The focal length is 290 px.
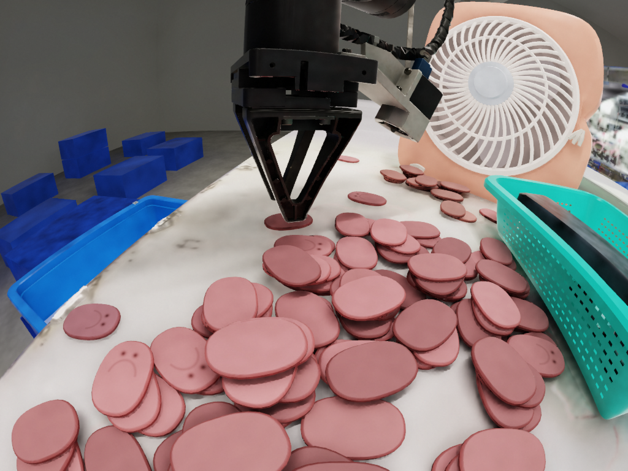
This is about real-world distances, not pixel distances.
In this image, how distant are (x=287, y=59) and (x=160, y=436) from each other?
152mm

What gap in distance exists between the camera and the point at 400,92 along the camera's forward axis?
163 millimetres

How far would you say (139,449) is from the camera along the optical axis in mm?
61

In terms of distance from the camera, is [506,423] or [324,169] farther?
[324,169]

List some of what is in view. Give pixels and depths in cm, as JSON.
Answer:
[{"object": "teal plastic basket", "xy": [549, 270], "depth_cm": 12.1}]

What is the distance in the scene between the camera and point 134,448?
6.1cm

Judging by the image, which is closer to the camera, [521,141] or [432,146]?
[521,141]

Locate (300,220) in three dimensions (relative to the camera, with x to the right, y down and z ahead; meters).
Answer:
(-0.008, -0.010, 0.181)

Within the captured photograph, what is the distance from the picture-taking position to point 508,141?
26.3 centimetres

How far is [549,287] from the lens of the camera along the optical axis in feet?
0.399

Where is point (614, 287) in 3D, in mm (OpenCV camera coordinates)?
(160, 28, 89)

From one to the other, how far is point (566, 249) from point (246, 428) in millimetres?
148

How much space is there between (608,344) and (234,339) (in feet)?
0.500

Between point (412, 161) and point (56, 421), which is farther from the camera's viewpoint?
point (412, 161)

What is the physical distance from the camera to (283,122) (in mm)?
134

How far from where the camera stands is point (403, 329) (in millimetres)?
110

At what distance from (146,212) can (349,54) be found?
0.611m

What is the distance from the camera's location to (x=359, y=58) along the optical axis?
0.379 feet
